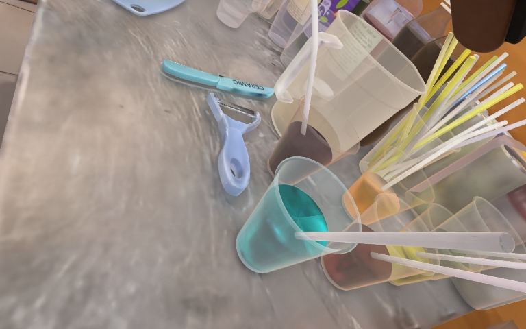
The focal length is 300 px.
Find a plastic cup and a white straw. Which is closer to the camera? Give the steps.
Plastic cup: at (281, 208), depth ≈ 18.4 cm
White straw: at (484, 86), depth ≈ 38.6 cm
Compare the depths: 18.4 < 38.6
Answer: plastic cup
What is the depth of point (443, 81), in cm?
37.2
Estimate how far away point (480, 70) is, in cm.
38.4
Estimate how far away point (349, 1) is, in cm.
51.7
